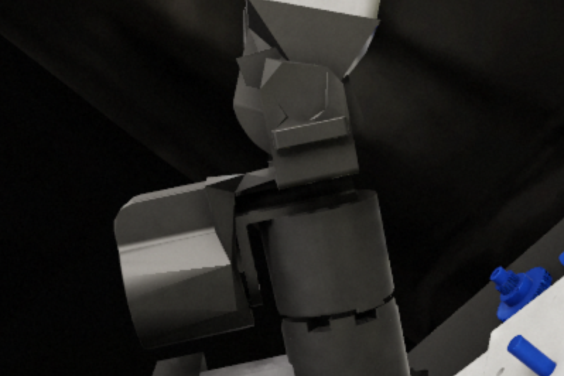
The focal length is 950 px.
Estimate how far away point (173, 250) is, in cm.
42.1
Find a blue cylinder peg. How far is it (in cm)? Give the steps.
Pixel: (522, 351)
Edge pixels: (511, 340), (551, 373)
Size in pixels = sqrt((551 - 511)^2 + (373 - 340)^2) = 52 px
Physical size ≈ 3.9 cm
Distance from the camera = focal length * physical size / size in pixels = 950 * 3.9 / 52 = 71.2 cm
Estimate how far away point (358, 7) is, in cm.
39.7
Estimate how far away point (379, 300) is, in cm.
43.4
